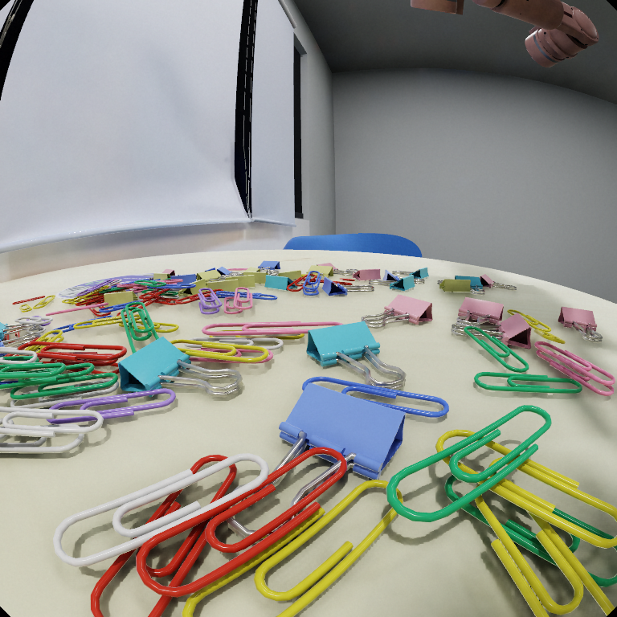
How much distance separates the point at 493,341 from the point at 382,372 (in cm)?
4.5

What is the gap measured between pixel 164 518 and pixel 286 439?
0.026 metres

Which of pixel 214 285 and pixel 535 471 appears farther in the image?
pixel 214 285

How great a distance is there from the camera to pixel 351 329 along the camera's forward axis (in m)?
0.089

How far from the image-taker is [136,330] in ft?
0.297

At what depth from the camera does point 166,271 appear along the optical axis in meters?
0.246

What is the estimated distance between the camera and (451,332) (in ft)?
0.333

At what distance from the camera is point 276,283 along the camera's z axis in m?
0.187

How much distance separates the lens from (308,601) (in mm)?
20

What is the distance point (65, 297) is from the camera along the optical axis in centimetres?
18.2

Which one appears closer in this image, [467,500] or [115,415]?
[467,500]

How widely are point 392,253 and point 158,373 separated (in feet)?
3.069

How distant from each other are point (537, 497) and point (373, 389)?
0.140 feet

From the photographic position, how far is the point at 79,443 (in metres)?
0.040

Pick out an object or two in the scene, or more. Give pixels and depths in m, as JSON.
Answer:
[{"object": "blue binder clip", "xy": [359, 435], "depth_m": 0.044}, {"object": "pink binder clip", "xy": [515, 329], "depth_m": 0.088}, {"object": "white paper clip", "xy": [189, 480], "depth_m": 0.034}, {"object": "teal binder clip", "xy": [157, 362], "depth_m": 0.069}, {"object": "green paper clip", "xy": [392, 489], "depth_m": 0.028}]

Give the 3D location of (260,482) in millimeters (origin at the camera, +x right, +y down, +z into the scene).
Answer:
(-6, 24, 35)

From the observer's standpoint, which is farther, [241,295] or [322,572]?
[241,295]

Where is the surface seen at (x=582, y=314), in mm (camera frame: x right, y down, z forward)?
(133, 3, 100)
